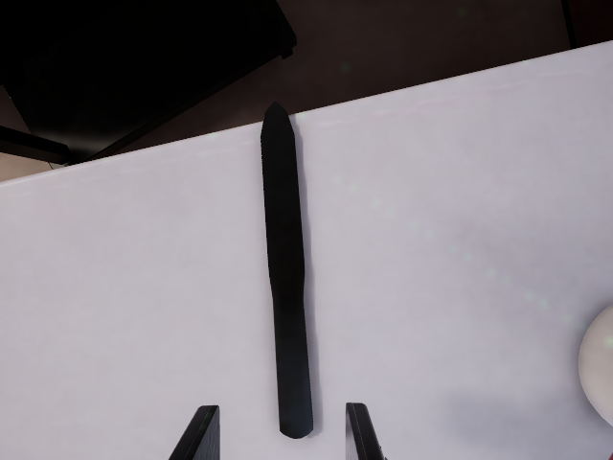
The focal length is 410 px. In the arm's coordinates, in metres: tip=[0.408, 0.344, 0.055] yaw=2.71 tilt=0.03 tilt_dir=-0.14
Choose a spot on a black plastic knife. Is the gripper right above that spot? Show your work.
Black plastic knife: pixel (286, 202)
Going straight down, the gripper lands at: (293, 362)
Error right in the image ≈ -0.004 m
Error up in the image ≈ 0.073 m
Image right, in the arm's axes = (cos(yaw), sin(yaw)) = (cos(2.71), sin(2.71)) = (-0.908, 0.418)
Image up, in the arm's axes = (-sin(yaw), cos(yaw)) = (-0.418, -0.908)
Move = error right * image right + error up * image up = -0.004 * (-0.908, 0.418) + 0.073 * (-0.418, -0.908) = (-0.027, -0.068) m
New position = tip + move = (0.408, 0.344) + (-0.027, -0.068) = (0.381, 0.276) m
Length of the move = sqrt((-0.027)^2 + (-0.068)^2) = 0.073 m
Lined up (within 0.02 m)? 0.073 >= 0.02, so no
